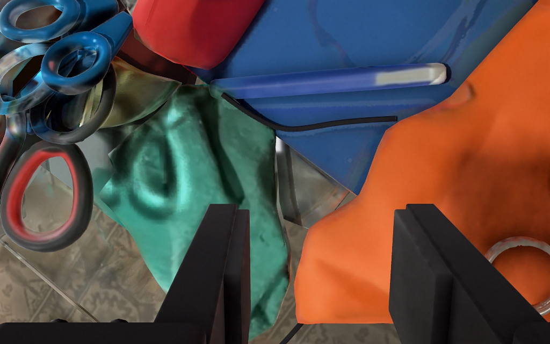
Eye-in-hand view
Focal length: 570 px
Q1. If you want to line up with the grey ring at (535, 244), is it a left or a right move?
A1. Right

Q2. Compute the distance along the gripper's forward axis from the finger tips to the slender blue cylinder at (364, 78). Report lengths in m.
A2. 0.184 metres

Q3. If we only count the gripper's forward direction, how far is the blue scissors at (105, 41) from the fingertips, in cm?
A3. 13.9 centimetres

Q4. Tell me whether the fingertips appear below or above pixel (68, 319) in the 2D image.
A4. Above

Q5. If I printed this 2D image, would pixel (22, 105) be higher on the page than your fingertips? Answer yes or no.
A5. Yes

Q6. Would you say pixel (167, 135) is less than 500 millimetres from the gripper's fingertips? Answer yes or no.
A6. Yes

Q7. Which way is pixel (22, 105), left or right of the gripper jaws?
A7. Left

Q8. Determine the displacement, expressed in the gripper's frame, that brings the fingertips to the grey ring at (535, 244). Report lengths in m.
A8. 0.103 metres right, then 0.040 metres down, then 0.104 metres forward

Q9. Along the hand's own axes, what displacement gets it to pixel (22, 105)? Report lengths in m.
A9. 0.127 metres left, then 0.017 metres up, then 0.133 metres forward

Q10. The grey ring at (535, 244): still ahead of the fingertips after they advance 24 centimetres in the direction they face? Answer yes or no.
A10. No

